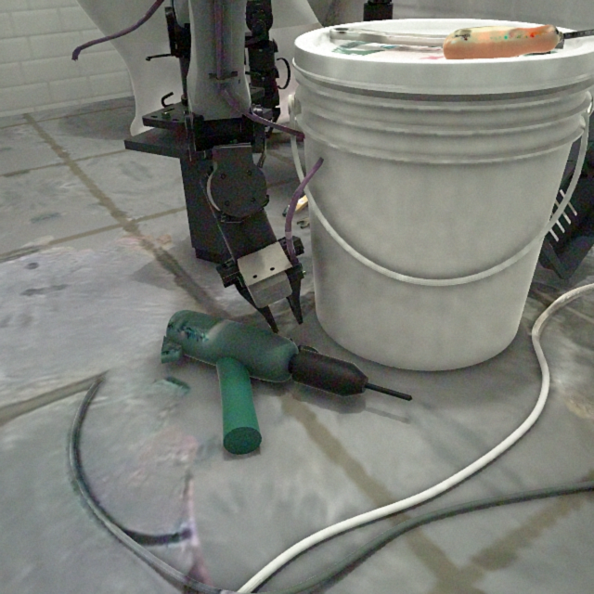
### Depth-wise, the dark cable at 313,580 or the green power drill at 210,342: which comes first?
The dark cable, it seems.

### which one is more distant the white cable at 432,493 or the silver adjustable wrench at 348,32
The silver adjustable wrench is further away.

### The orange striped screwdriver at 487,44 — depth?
51.4 cm.

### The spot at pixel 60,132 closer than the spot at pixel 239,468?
no

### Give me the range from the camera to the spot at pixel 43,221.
104.6 cm or so.

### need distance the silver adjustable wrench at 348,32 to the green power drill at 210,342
Around 38.0 cm, point to point.

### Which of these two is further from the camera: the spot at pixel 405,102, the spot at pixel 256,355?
It's the spot at pixel 256,355.

